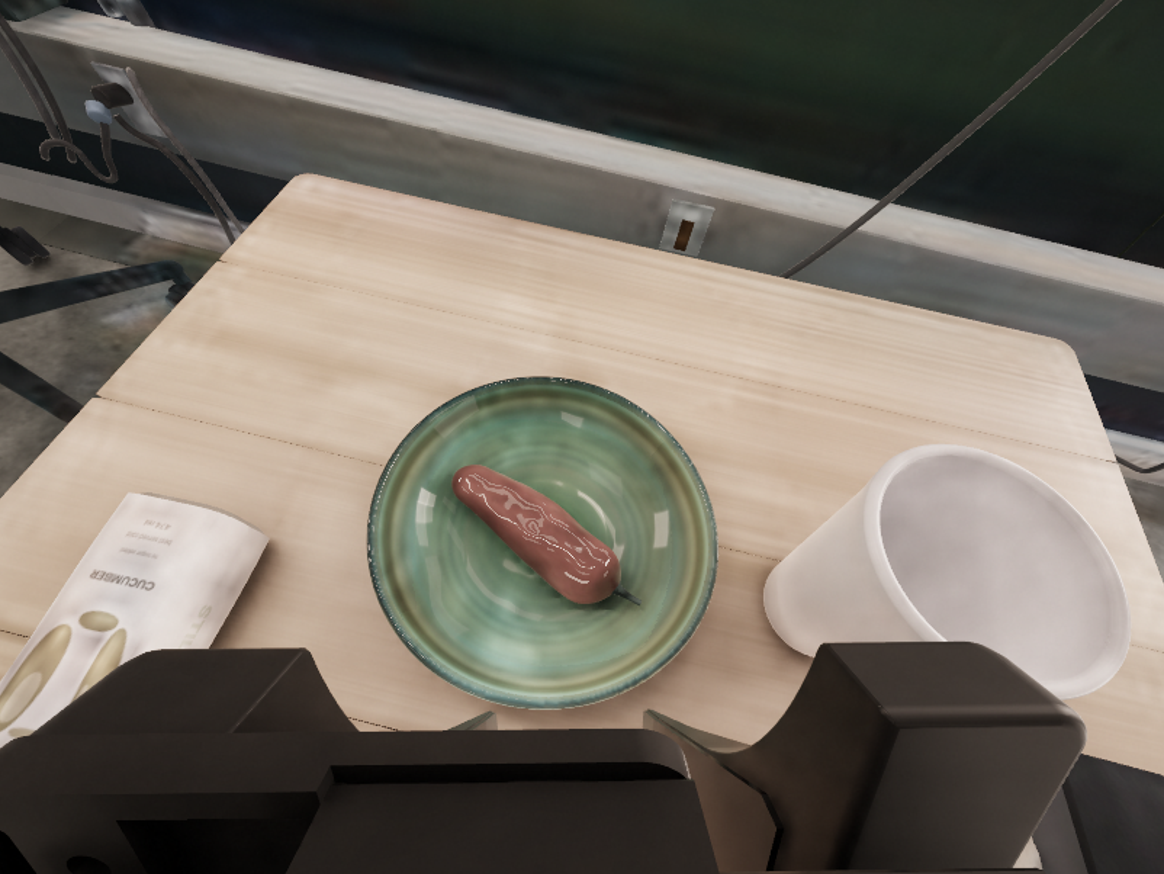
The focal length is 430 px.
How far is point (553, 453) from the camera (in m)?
0.309
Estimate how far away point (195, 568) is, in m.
0.224
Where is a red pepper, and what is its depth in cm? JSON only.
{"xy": [544, 550], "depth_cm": 25.1}
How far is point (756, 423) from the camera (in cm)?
35.3
